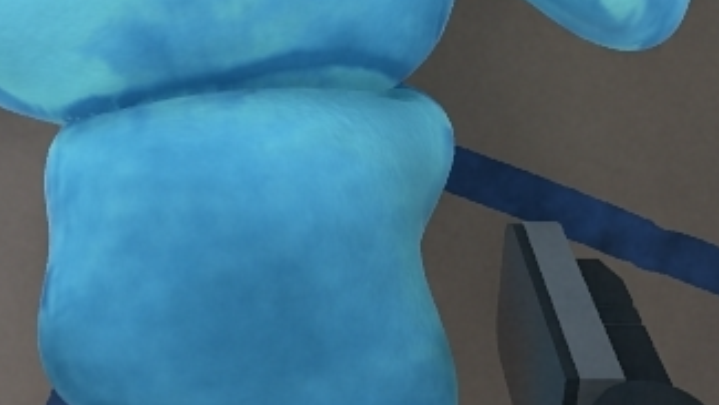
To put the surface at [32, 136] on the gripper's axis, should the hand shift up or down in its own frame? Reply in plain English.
To aim directly at the surface at [32, 136], the end effector must shift, in its own frame, down.
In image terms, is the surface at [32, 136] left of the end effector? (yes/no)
yes
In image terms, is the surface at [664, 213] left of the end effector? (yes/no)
no
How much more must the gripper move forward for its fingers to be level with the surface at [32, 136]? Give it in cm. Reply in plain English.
Along the tool axis, the surface at [32, 136] sits beyond the tool tip by 6.7 centimeters.
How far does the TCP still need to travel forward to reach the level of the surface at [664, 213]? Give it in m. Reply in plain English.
Along the tool axis, the surface at [664, 213] sits beyond the tool tip by 0.060 meters.
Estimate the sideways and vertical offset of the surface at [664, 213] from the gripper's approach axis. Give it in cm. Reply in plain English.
To center the surface at [664, 213] on the tool axis, the gripper moves 8.9 centimeters to the right and 2.8 centimeters down.
